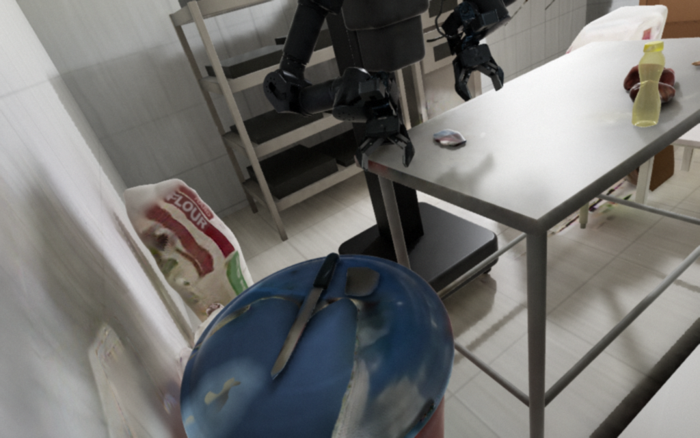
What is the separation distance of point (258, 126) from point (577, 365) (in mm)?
2122

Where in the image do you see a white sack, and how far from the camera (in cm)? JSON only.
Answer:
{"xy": [155, 209], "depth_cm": 150.2}

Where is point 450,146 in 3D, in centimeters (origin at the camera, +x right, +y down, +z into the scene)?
(26.5, -19.2, 102.2)

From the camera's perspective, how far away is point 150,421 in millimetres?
679

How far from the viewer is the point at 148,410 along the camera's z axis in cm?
70.0

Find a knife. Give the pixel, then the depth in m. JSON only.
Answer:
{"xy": [323, 277], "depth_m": 0.904}

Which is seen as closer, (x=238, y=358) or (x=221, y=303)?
(x=238, y=358)

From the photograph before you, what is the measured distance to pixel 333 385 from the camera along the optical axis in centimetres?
67.5

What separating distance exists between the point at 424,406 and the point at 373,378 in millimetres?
95

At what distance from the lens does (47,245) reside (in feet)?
2.13

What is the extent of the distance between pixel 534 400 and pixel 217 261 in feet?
4.03

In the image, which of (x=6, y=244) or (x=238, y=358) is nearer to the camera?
(x=6, y=244)

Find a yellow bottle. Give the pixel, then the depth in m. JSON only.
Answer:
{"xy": [651, 68], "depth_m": 0.799}

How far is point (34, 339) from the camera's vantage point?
1.479 feet

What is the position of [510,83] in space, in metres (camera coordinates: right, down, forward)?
(0.570, -0.481, 1.369)

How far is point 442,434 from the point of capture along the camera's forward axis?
860 mm

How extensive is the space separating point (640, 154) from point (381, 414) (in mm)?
718

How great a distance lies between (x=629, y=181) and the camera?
2.13 metres

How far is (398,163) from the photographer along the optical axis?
101.6cm

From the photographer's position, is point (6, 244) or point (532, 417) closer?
point (6, 244)
